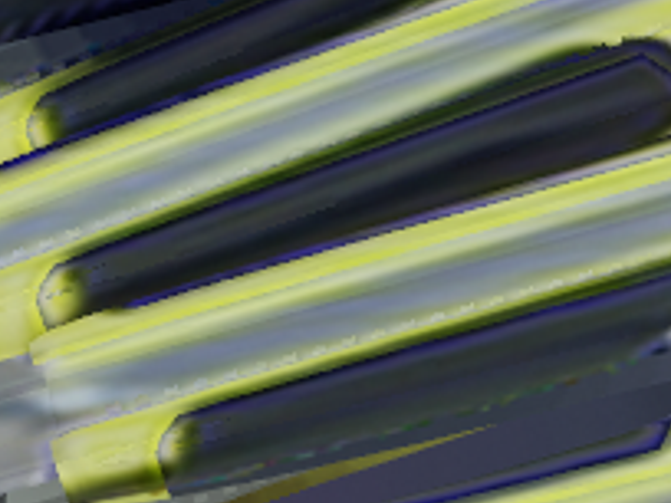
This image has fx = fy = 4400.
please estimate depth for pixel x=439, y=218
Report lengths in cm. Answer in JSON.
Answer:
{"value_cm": 58.3}
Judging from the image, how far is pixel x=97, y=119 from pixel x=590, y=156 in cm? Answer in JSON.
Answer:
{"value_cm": 7.0}
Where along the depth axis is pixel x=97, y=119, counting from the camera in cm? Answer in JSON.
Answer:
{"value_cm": 61.2}
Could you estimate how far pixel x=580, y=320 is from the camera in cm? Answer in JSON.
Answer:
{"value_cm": 56.9}
